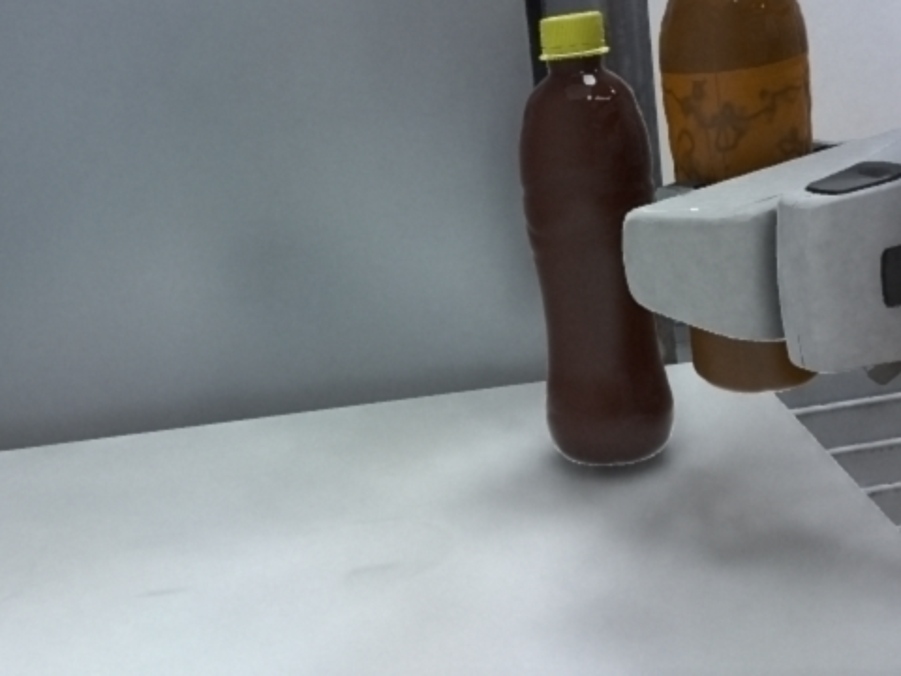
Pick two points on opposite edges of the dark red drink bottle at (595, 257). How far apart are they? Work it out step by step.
Physical size ≈ 20.0 cm
Endpoints: (573, 52), (617, 463)
Apparent size = sqrt((617 - 573)^2 + (463 - 52)^2) = 413 px
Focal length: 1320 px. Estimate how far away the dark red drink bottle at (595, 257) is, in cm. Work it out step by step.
Distance = focal length * physical size / apparent size = 1320 * 20.0 / 413 = 63.9 cm
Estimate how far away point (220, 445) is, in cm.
78.5
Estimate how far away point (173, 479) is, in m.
0.741
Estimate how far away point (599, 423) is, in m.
0.650
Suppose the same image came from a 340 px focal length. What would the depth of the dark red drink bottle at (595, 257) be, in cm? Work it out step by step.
Distance = focal length * physical size / apparent size = 340 * 20.0 / 413 = 16.5 cm
